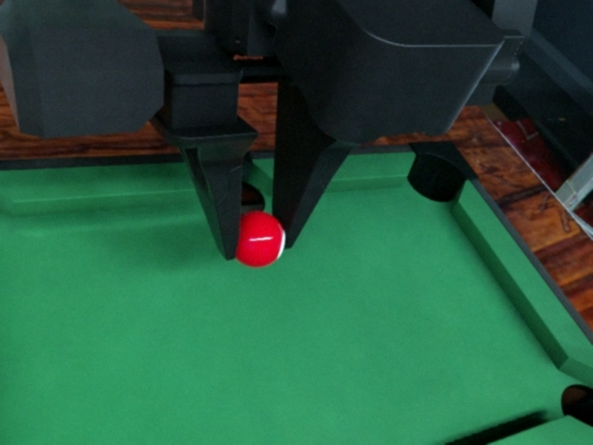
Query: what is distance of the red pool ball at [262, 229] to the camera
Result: 238 mm.
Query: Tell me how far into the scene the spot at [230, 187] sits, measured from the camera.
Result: 213 mm.
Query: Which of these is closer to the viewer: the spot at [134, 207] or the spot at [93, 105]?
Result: The spot at [93, 105].
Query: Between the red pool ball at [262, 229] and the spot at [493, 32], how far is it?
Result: 124 mm.
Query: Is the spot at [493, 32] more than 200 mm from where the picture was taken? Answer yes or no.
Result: No.
